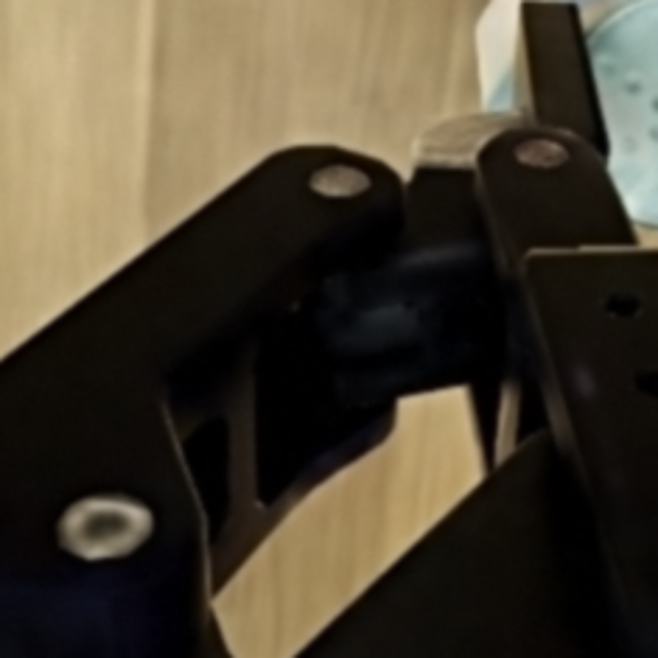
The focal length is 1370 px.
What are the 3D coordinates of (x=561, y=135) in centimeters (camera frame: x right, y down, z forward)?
(2.2, -1.8, 12.6)

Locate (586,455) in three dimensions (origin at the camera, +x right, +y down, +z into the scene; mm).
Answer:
(16, 8, 85)

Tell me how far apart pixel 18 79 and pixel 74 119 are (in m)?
0.012

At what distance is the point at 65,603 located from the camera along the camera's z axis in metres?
0.082

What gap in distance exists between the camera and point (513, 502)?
0.092m

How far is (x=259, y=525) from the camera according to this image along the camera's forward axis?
119 mm

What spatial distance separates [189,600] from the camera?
86 mm

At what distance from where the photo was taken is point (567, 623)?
8.3 cm

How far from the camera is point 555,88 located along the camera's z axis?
14.0 centimetres

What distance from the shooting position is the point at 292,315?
0.432 feet

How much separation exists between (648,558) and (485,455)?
0.047 metres

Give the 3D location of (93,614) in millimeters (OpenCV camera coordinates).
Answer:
(-14, 16, 83)

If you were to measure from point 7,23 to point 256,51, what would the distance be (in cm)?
4.5

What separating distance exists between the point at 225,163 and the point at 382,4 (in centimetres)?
4.2

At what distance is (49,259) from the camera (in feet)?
0.875

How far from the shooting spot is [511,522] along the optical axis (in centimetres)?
9.1
